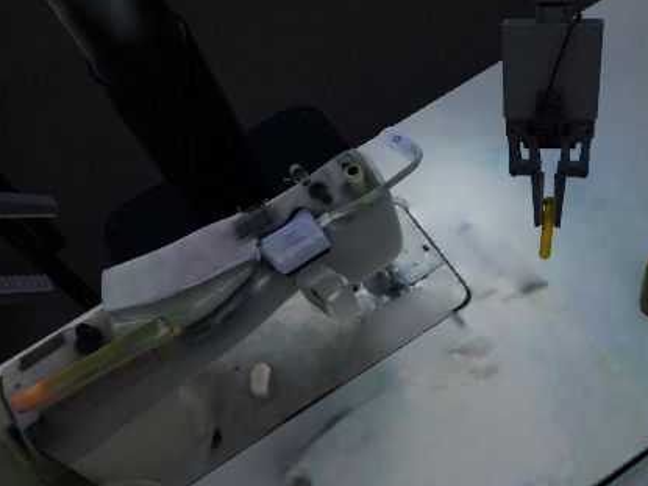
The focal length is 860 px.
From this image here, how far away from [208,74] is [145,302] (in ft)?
1.84

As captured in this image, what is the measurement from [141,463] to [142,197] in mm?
976

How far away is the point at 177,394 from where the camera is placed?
3.048 feet

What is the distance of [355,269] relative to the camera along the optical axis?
928mm

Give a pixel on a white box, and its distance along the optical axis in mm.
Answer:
[288,255], 819 mm

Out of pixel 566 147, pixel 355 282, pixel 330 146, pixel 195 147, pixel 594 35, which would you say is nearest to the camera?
pixel 594 35

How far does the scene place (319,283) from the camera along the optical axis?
846 millimetres

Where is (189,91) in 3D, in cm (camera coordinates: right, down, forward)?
(-19.2, -21.9, 127.3)

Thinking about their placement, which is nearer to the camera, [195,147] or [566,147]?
[566,147]

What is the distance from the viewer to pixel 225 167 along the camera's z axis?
1.42m

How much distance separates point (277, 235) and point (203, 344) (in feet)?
0.43

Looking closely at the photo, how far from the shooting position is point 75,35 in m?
1.17

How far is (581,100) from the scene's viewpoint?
829 mm

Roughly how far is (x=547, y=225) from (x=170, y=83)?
60.4 cm

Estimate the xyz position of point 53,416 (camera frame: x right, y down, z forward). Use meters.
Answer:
(-0.253, 0.163, 0.840)

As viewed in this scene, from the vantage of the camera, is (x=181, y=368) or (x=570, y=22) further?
(x=181, y=368)

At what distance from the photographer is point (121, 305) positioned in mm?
848

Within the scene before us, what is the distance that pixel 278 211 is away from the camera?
87.5 cm
